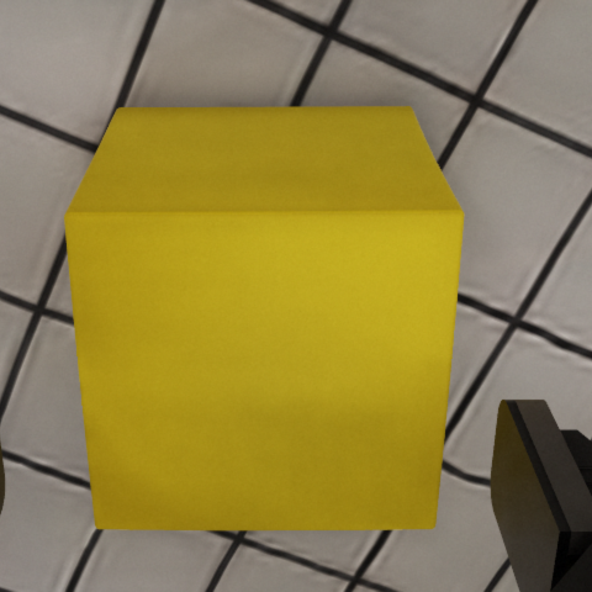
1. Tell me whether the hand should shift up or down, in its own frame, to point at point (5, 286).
Go down.
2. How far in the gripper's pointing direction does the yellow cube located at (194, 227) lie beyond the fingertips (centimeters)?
1.3cm or so.
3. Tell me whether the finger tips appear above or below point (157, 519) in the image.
The finger tips appear above point (157, 519) in the image.
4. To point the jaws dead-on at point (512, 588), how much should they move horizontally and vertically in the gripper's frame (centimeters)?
Move 7.7cm to the right and 11.1cm down.
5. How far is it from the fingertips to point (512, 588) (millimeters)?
approx 158mm
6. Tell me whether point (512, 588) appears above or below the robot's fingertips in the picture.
In the picture, point (512, 588) is below the robot's fingertips.
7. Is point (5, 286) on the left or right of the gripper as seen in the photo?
Confirmed: left.
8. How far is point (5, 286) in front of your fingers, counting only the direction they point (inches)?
I'd say 3.3in.
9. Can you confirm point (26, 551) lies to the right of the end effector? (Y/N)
N.
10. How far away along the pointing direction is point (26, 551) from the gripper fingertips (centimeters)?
About 8.3cm.
